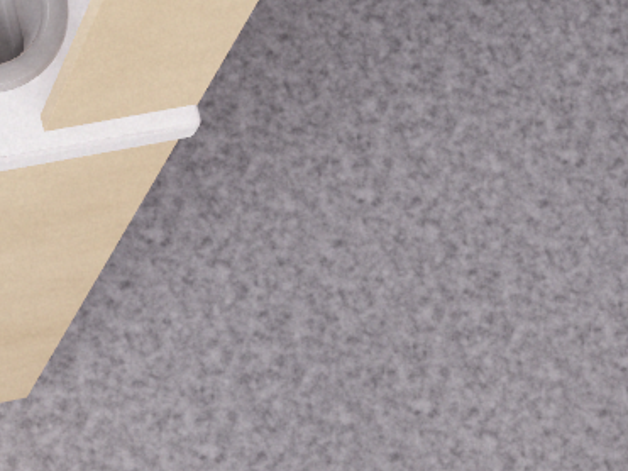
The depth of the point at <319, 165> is 2.22 m.
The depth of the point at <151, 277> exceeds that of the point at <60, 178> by 0.58 m.
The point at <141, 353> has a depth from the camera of 2.15 m.
